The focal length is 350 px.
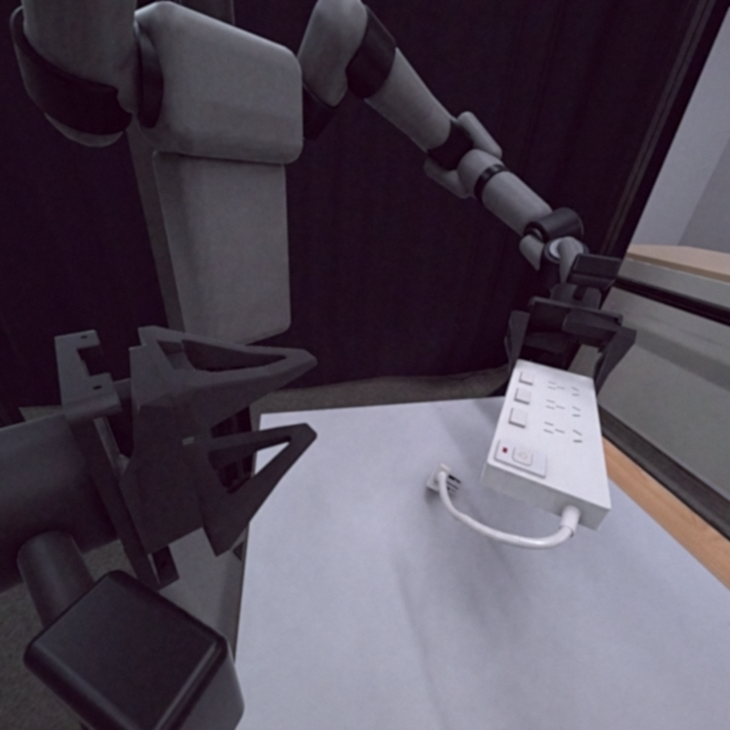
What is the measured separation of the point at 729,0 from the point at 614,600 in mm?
1528

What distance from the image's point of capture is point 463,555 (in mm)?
380

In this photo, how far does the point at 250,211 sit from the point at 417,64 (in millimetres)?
1149

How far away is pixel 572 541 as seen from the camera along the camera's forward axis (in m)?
0.404

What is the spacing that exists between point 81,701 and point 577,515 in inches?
10.79

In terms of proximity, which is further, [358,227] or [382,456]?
[358,227]

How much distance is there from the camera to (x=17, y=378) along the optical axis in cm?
137.8

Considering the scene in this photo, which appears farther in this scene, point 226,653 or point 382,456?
point 382,456

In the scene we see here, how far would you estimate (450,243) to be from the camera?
151.2cm

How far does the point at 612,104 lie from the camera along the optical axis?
130.7 centimetres

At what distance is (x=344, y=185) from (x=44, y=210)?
0.994 meters

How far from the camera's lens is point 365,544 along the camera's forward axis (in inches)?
15.08

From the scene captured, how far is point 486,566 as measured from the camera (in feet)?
1.215

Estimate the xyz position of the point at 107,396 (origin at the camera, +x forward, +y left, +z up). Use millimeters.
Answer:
(108, 80, -10)

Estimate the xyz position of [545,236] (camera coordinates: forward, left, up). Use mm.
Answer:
(494, -258, 184)

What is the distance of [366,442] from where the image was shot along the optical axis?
20.85 inches
